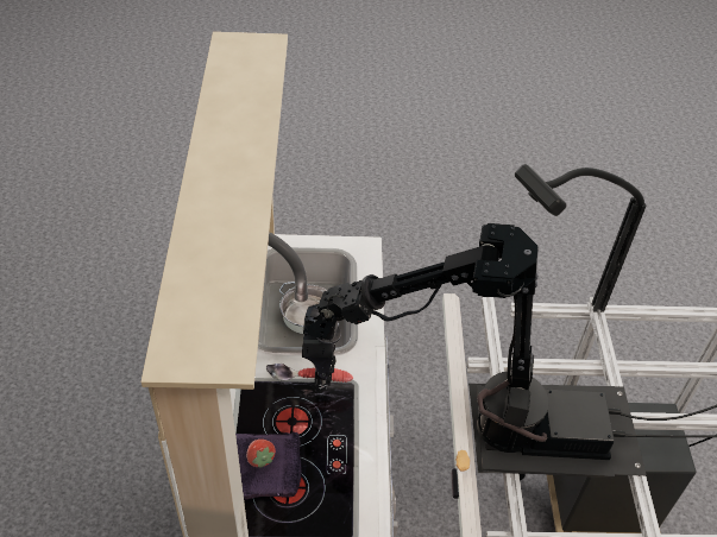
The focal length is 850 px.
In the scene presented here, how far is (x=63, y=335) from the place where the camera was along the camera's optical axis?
2225 millimetres

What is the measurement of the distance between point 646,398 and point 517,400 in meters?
1.09

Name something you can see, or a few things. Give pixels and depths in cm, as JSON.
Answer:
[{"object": "red toy", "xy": [258, 456], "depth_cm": 123.7}, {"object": "tap spout", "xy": [301, 290], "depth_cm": 138.5}]

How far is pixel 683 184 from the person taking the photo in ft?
8.96

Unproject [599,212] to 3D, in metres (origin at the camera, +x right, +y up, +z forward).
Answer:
(0.744, 0.174, 2.628)

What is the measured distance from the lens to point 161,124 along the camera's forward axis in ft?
9.29

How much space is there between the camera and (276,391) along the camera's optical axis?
1365 millimetres

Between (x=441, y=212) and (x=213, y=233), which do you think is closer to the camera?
(x=213, y=233)

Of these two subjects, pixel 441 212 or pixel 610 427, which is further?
pixel 441 212

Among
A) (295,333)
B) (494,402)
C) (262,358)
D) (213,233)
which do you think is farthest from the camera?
(295,333)

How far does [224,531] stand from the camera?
1129 mm

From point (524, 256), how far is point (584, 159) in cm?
185.9

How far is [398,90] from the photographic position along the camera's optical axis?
3011 mm

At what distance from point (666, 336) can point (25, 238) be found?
1.82m

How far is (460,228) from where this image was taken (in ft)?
8.38

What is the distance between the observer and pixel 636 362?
146.0 cm

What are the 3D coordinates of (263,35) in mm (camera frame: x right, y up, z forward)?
(-144, 353, 1288)

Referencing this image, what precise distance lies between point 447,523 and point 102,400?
2.901ft
